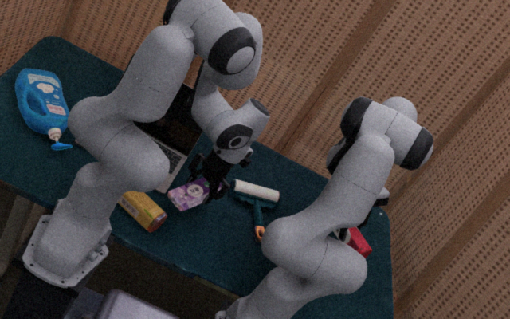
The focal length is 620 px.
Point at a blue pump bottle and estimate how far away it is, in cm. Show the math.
Pixel: (37, 83)
Endpoints: (19, 107), (62, 95)
Size in pixels = √((62 - 19)² + (107 - 95)²) = 45 px
Physical size ≈ 13.4 cm
Depth = focal length · physical size / size in pixels = 620 · 13.4 / 45 = 184.6 cm
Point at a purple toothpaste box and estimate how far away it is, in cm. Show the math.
Pixel: (184, 201)
Endpoints: (186, 184), (195, 206)
Size in pixels = √((195 - 186)² + (206 - 184)²) = 24 px
Physical size ≈ 7.1 cm
Depth = focal length · physical size / size in pixels = 620 · 7.1 / 24 = 183.4 cm
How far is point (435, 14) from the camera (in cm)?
214.1
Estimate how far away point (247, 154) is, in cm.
172.7
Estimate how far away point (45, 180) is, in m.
1.646
